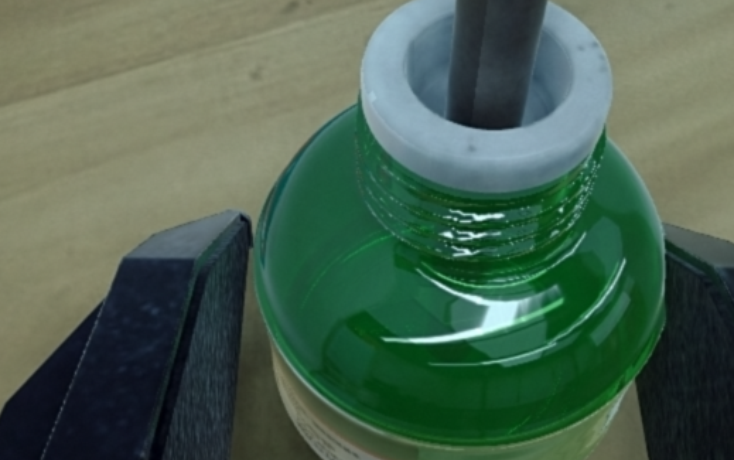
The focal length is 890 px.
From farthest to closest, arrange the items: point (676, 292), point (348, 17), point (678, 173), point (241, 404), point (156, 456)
point (348, 17) > point (678, 173) > point (241, 404) > point (676, 292) > point (156, 456)

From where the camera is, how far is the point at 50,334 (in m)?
0.123

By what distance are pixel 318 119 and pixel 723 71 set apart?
0.073 metres

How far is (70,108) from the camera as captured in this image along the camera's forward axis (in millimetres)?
149

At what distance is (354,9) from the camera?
0.165 m

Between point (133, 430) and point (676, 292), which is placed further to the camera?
point (676, 292)

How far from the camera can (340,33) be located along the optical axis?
0.161 m

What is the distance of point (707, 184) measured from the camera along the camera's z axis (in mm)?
141

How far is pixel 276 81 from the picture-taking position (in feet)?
0.504

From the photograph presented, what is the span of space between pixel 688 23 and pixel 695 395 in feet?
0.339

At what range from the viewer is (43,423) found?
0.236ft

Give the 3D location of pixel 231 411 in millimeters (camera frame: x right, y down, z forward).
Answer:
(-15, 20, 96)

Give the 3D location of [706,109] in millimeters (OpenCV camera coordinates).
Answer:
(58, -21, 152)

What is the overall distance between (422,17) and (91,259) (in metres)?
0.073

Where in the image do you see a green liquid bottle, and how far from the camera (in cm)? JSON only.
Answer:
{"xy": [453, 309], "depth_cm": 8.1}

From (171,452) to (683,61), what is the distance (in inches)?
4.97

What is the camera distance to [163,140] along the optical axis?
14.5 centimetres

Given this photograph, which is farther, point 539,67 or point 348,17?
point 348,17
